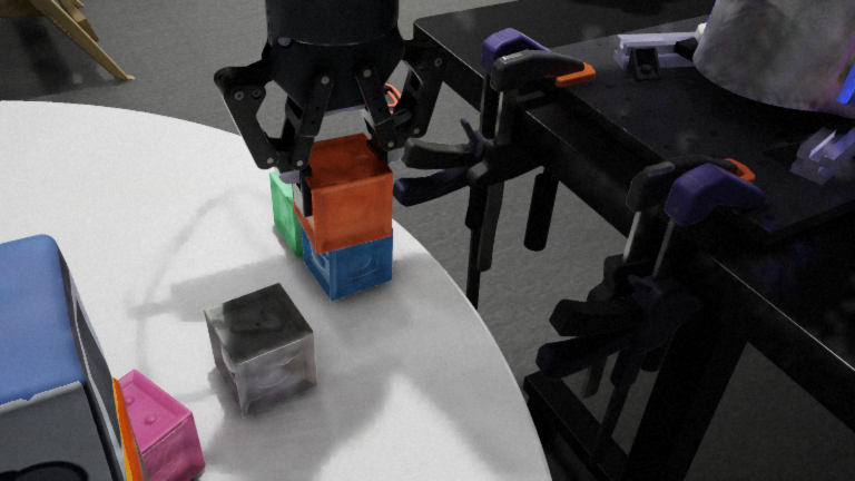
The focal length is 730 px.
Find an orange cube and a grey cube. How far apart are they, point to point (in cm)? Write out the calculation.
Orange cube: at (341, 222), depth: about 47.1 cm
Grey cube: at (258, 374), depth: about 46.3 cm
Gap in the image plane: about 11.0 cm
Depth gap = 47.1 - 46.3 = 0.8 cm
Distance = sqrt(gap in the image plane^2 + depth gap^2) = sqrt(11.0^2 + 0.8^2) = 11.0 cm
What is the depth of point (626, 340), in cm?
53.9
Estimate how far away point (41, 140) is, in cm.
72.1
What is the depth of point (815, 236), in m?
0.513
